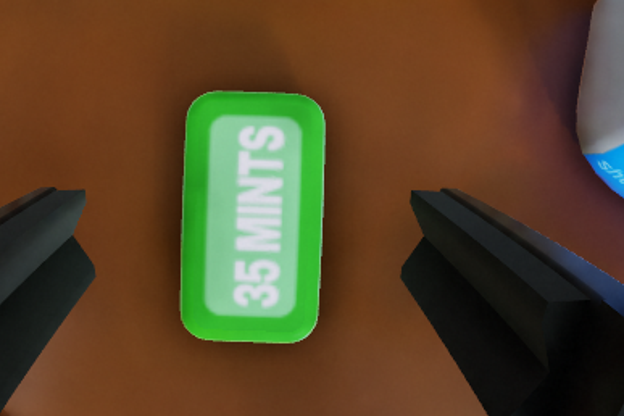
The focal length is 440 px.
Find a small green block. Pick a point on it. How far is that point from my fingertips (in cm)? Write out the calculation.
Where the fingertips would meet: pixel (248, 218), depth ≈ 10.9 cm
Small green block: pixel (236, 170), depth ≈ 13.4 cm
Ahead = object depth − fingertip depth = 13.4 − 10.9 = 2.5 cm
Right of the fingertips ≈ -0.4 cm
Down from the fingertips ≈ -1.7 cm
Straight-line distance = √(ahead² + right² + down²) = √(2.5² + (-0.4)² + (-1.7)²) = 3.0 cm
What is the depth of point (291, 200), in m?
0.14
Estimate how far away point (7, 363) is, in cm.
6.1
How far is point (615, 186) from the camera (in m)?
0.15
